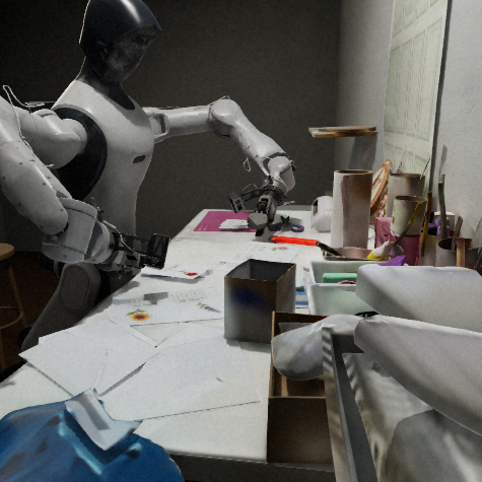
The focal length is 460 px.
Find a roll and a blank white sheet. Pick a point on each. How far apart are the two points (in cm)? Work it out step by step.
Roll: pixel (358, 203), depth ~ 109.3 cm
Blank white sheet: pixel (66, 359), depth ~ 65.5 cm
Gap across the image ~ 60.6 cm
Depth gap = 109.3 - 65.5 = 43.8 cm
Distance = sqrt(gap across the image**2 + depth gap**2) = sqrt(60.6**2 + 43.8**2) = 74.8 cm
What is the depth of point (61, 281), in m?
1.48
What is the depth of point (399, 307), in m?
0.32
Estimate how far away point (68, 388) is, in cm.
58.6
